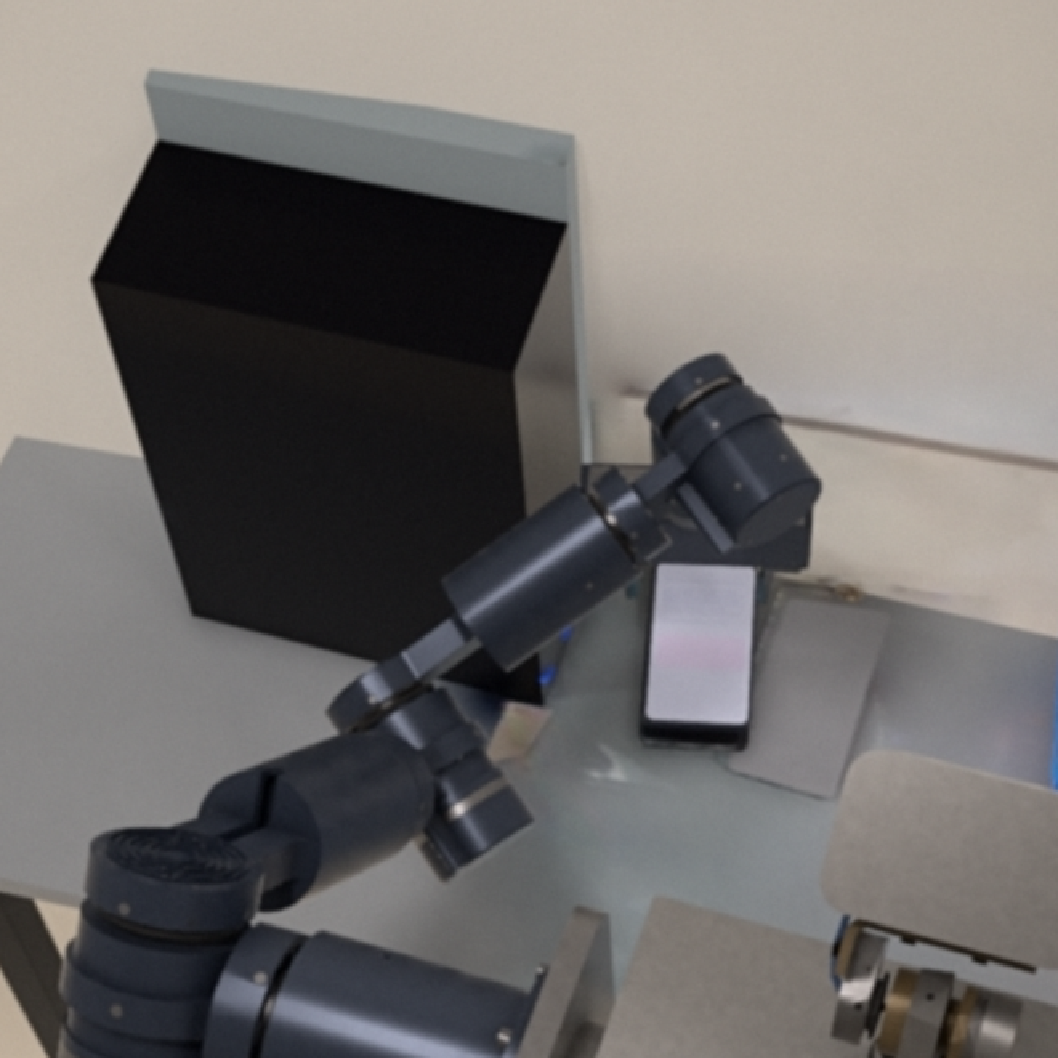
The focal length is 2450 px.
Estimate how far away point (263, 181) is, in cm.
166.7
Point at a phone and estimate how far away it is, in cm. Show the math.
Pixel: (704, 653)
Opposite edges: (647, 644), (754, 650)
Size in the image = sqrt((754 - 647)^2 + (650 - 644)^2) = 107 px
Physical size: about 8.2 cm
Depth = focal length * physical size / size in the image = 2450 * 8.2 / 107 = 187.8 cm
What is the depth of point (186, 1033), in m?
1.273
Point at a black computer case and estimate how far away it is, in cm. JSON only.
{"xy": [377, 449], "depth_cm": 168.5}
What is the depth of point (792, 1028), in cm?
115.5
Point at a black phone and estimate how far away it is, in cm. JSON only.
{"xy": [674, 739], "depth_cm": 185.8}
